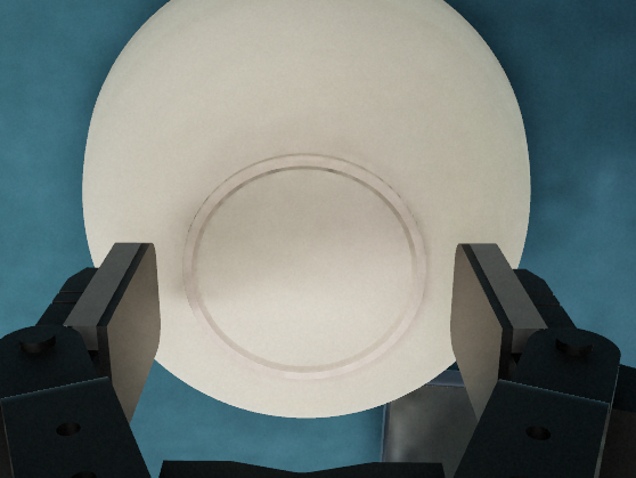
lateral delta fingertips to the spot at pixel <364, 154>
Use mm.
Answer:
11 mm right, approximately.
Would a 40 mm advance of the TCP along its approach vector fall short of the spot at pixel <377, 72>?
Answer:
No.
Lateral shift needed to align the end effector with the spot at pixel <377, 72> in mm?
Answer:
About 14 mm right, I think.
